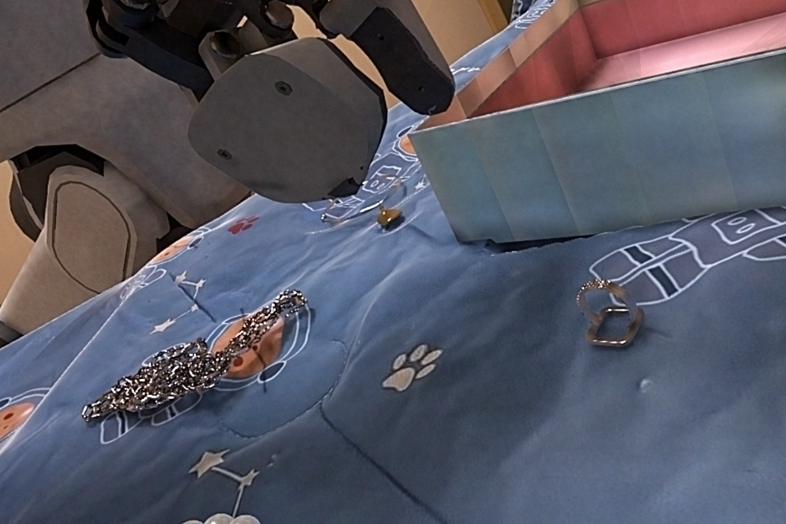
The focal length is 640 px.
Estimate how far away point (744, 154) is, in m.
0.203
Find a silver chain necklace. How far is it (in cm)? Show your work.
Position in the image: (223, 361)
Edge pixels: (84, 420), (270, 329)
Span in pixels = sqrt((270 - 84)^2 + (420 - 329)^2) = 207 px
Physical span ≈ 9.1 cm
Depth = focal length * physical span / span in pixels = 640 * 9.1 / 207 = 28.1 cm
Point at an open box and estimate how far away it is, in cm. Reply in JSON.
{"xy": [758, 121], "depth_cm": 19.5}
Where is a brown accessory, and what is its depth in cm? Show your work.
Position in the image: (609, 286)
Edge pixels: (577, 300), (637, 330)
Span in pixels = sqrt((637 - 577)^2 + (330 - 300)^2) = 67 px
Physical span ≈ 1.9 cm
Depth = focal length * physical span / span in pixels = 640 * 1.9 / 67 = 18.1 cm
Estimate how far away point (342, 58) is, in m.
0.162
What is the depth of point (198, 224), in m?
0.680
